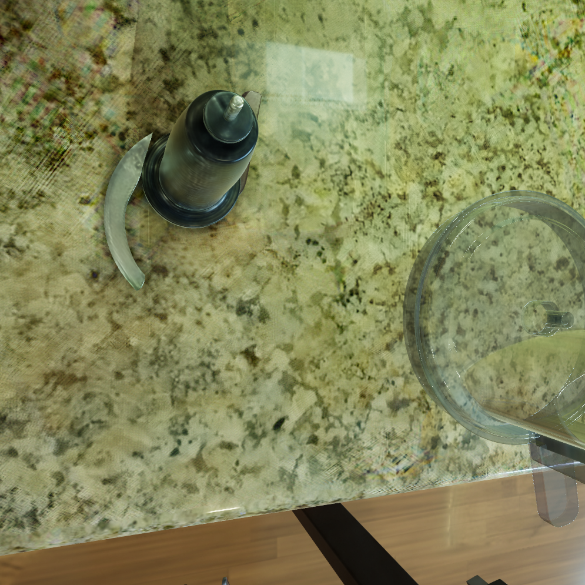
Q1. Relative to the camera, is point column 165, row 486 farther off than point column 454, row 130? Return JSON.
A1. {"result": false}

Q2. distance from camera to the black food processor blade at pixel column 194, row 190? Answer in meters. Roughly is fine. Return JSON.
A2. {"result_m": 0.27}

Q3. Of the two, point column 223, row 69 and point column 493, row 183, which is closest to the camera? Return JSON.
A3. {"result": "point column 223, row 69"}

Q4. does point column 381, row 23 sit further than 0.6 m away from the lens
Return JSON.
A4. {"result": false}

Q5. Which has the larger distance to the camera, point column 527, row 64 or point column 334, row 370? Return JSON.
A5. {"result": "point column 527, row 64"}

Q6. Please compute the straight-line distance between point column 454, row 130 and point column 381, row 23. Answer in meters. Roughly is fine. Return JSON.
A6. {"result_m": 0.10}

